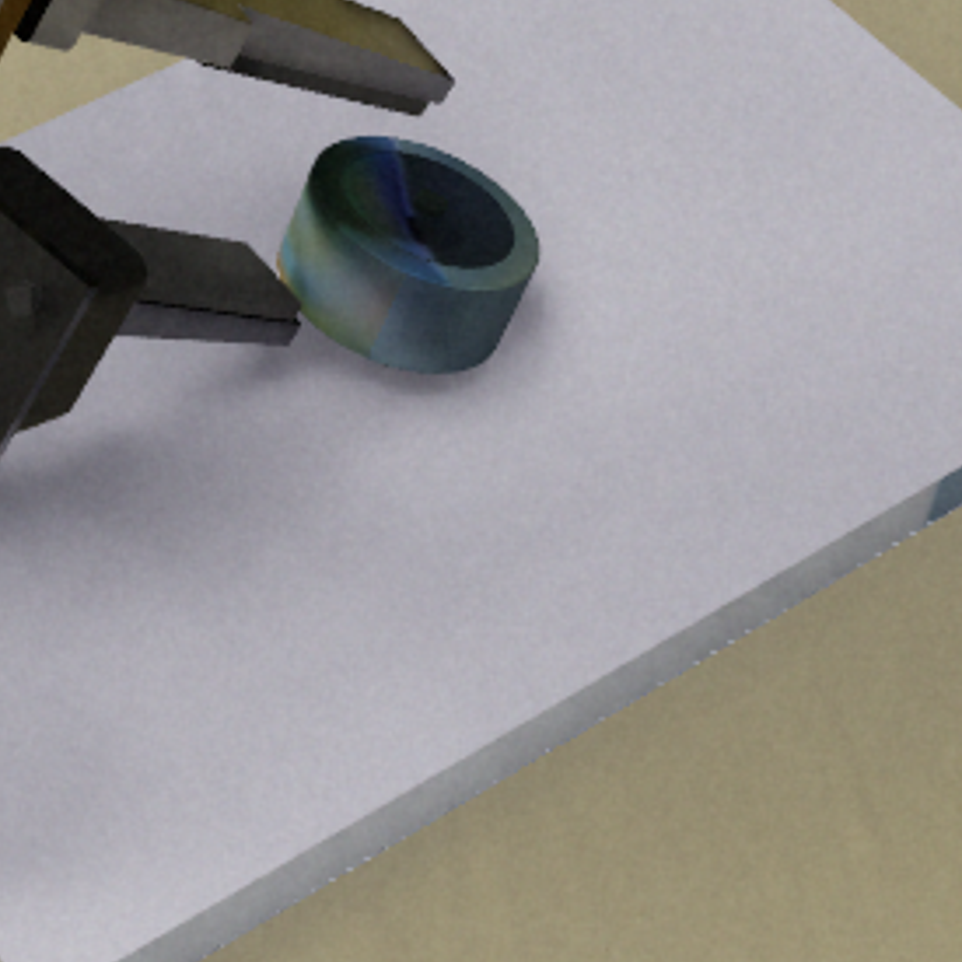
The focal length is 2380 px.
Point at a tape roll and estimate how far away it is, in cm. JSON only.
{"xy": [439, 278], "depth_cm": 34.5}
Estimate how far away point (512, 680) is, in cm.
33.5
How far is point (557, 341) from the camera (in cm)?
37.2
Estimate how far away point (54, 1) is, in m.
0.268
